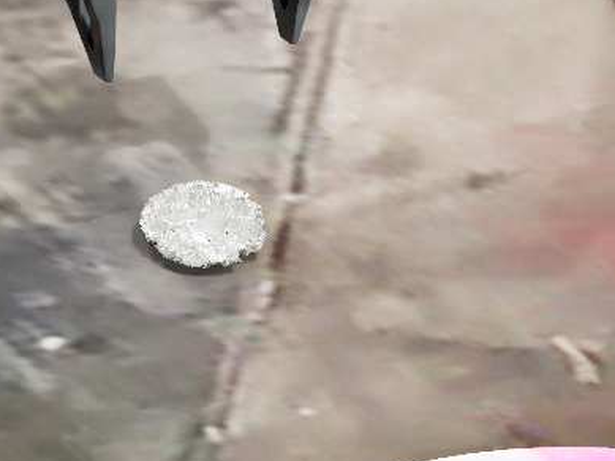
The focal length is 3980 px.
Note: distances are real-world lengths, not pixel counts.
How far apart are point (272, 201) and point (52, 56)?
0.178 m

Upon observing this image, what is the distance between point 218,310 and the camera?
5.768ft

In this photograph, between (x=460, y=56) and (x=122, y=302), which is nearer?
(x=122, y=302)

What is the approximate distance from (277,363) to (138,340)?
0.209 ft

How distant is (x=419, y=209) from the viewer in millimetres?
1833

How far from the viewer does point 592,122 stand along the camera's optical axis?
1.903 metres

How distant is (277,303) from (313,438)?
10.7cm

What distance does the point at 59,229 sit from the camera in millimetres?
1817

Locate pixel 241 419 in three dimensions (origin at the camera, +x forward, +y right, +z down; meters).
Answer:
(1.684, -0.028, 0.080)

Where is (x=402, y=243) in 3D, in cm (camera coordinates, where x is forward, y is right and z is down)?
(180.7, 4.3, 0.6)

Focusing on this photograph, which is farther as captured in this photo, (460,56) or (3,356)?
(460,56)

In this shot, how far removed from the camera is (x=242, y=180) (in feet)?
6.086

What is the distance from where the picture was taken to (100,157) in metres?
1.874

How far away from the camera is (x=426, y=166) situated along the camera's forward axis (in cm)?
186.7

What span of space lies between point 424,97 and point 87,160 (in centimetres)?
17.1

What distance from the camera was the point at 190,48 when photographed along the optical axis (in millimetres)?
1966

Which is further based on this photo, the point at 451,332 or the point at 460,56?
the point at 460,56

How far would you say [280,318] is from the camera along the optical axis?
69.00 inches

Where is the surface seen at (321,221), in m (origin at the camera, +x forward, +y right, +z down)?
(1.823, 0.007, -0.004)

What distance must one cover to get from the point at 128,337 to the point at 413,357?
0.125 metres

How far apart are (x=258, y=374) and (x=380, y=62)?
11.29 inches
